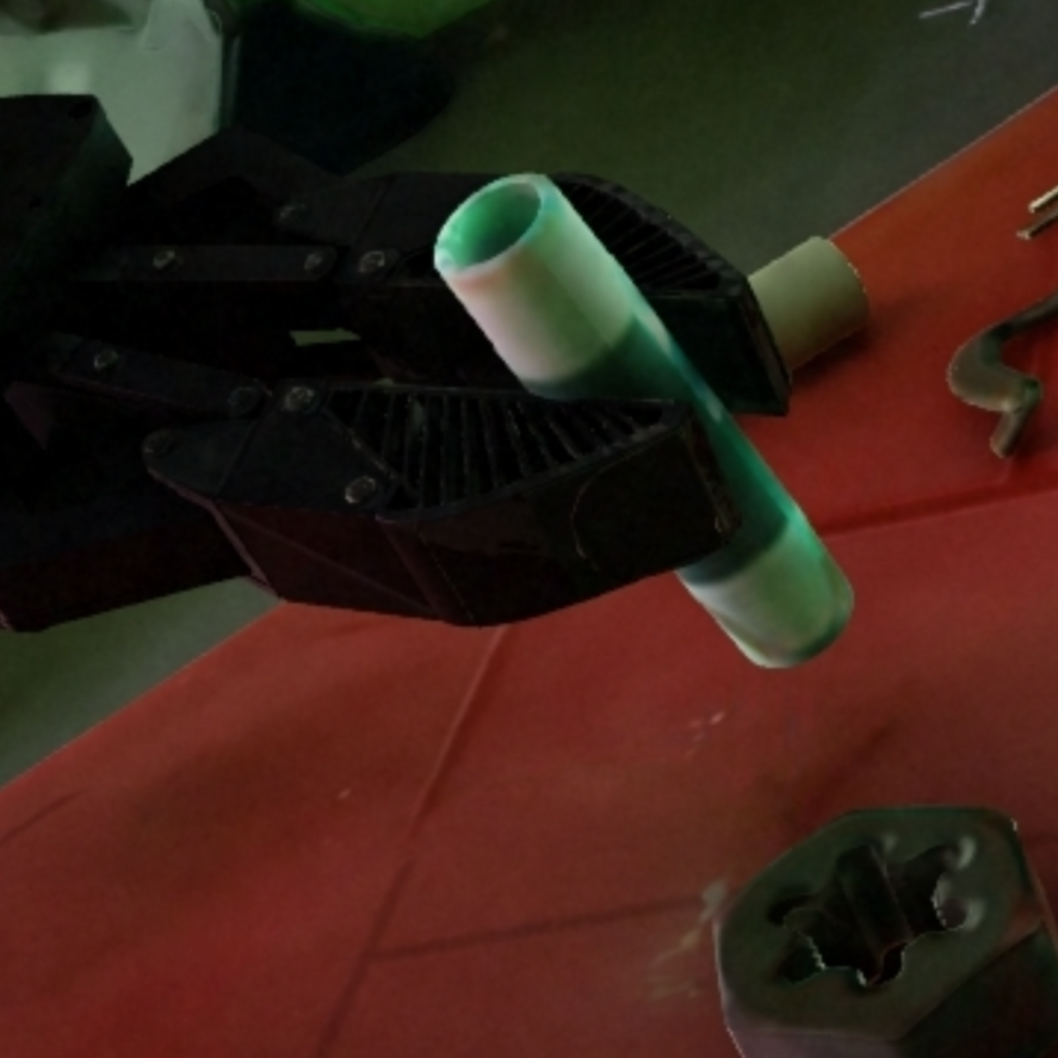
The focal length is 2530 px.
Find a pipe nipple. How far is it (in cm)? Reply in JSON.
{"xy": [763, 604], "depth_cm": 38.3}
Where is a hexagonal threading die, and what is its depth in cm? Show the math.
Location: (973, 1032)
Edge pixels: (733, 1041), (1048, 903)
Size in the image = √((1048 - 733)² + (1041 - 903)²) = 344 px
Actual size ≈ 5.4 cm
Distance = focal length × actual size / size in the image = 2530 × 5.4 / 344 = 39.7 cm
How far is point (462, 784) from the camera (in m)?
0.544
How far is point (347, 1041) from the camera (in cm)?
48.4
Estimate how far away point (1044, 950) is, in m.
0.394
